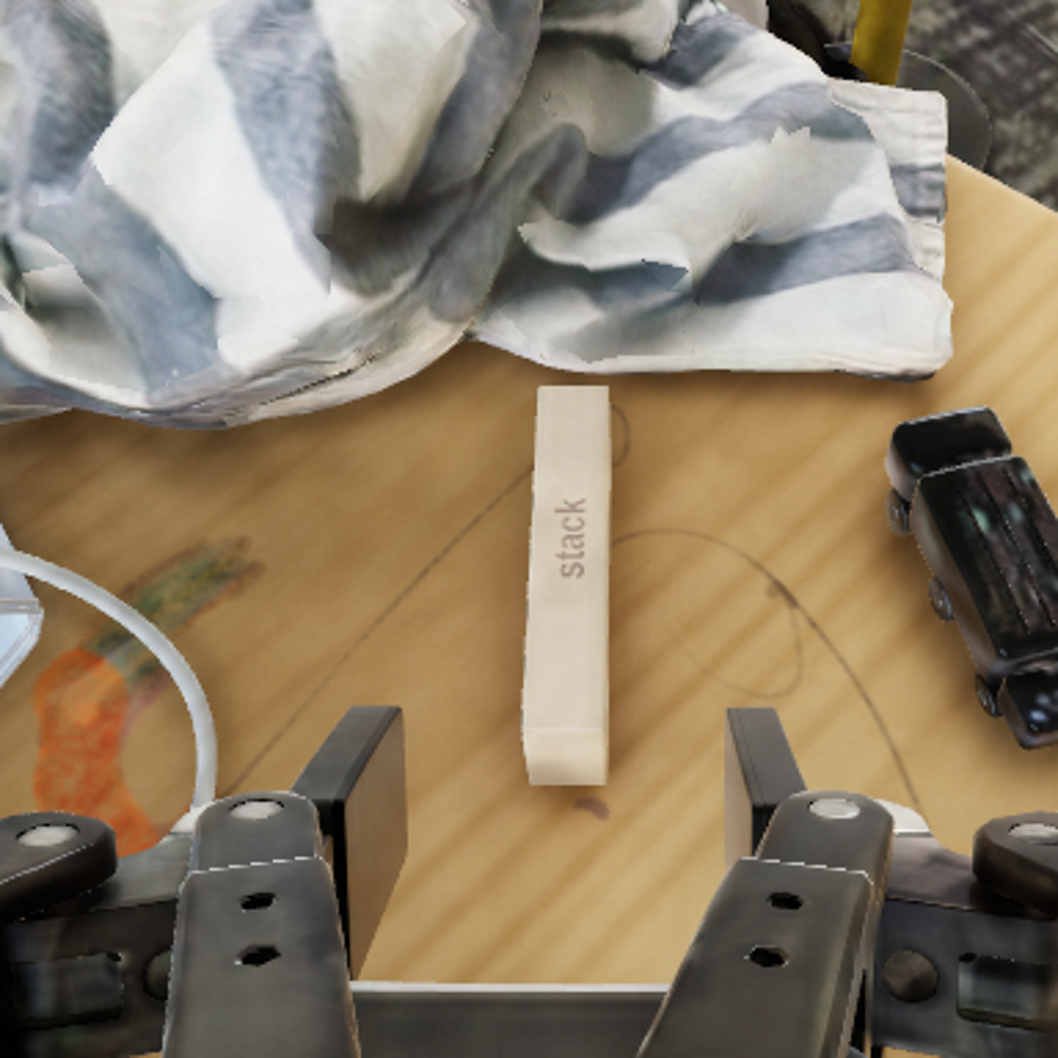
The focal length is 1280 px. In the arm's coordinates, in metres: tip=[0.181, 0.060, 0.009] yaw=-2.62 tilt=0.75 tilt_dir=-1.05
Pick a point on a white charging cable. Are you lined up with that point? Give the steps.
White charging cable: at (180, 665)
Going straight down, the gripper lands at: (578, 905)
Offset right in the picture ≈ -0.075 m
Offset up in the picture ≈ 0.044 m
Picture right, in the arm's axes = (cos(yaw), sin(yaw)) = (cos(-2.62), sin(-2.62)) = (-0.867, -0.498)
Picture up, in the arm's axes = (-sin(yaw), cos(yaw)) = (0.498, -0.867)
Move = offset right × picture right + offset up × picture up = -0.075 × (-0.867, -0.498) + 0.044 × (0.498, -0.867) = (0.087, -0.001) m
Target = tip + move = (0.181, 0.060) + (0.087, -0.001) = (0.268, 0.059) m
Distance to move = √(0.087² + (-0.001)²) = 0.087 m
Lined up (within 0.02 m)? 0.087 ≥ 0.02, so no
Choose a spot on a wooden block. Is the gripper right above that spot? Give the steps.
Wooden block: at (574, 706)
Going straight down, the gripper lands at: (578, 905)
Offset right in the picture ≈ 0.000 m
Offset up in the picture ≈ 0.026 m
Picture right, in the arm's axes = (cos(yaw), sin(yaw)) = (cos(-2.62), sin(-2.62)) = (-0.867, -0.498)
Picture up, in the arm's axes = (-sin(yaw), cos(yaw)) = (0.498, -0.867)
Move = offset right × picture right + offset up × picture up = 0.000 × (-0.867, -0.498) + 0.026 × (0.498, -0.867) = (0.013, -0.023) m
Target = tip + move = (0.181, 0.060) + (0.013, -0.023) = (0.194, 0.037) m
Distance to move = √(0.013² + (-0.023)²) = 0.026 m
Lined up (within 0.02 m)? 0.026 ≥ 0.02, so no
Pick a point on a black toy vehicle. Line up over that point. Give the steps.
Black toy vehicle: at (1048, 593)
Going straight down, the gripper lands at: (578, 905)
Offset right in the picture ≈ 0.086 m
Offset up in the picture ≈ 0.052 m
Picture right, in the arm's axes = (cos(yaw), sin(yaw)) = (cos(-2.62), sin(-2.62)) = (-0.867, -0.498)
Picture up, in the arm's axes = (-sin(yaw), cos(yaw)) = (0.498, -0.867)
Move = offset right × picture right + offset up × picture up = 0.086 × (-0.867, -0.498) + 0.052 × (0.498, -0.867) = (-0.049, -0.088) m
Target = tip + move = (0.181, 0.060) + (-0.049, -0.088) = (0.132, -0.028) m
Distance to move = √((-0.049)² + (-0.088)²) = 0.101 m
Lined up before moving (within 0.02 m)? 0.101 ≥ 0.02, so no
